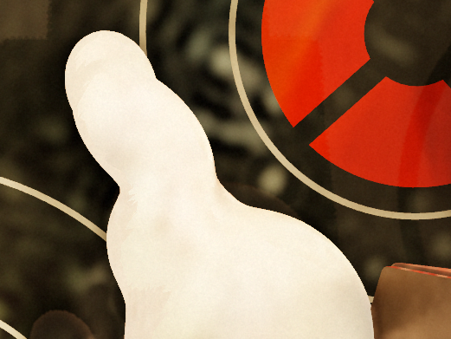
Relative to the fingertips, is pixel (389, 224) or pixel (447, 14) nearer? pixel (389, 224)
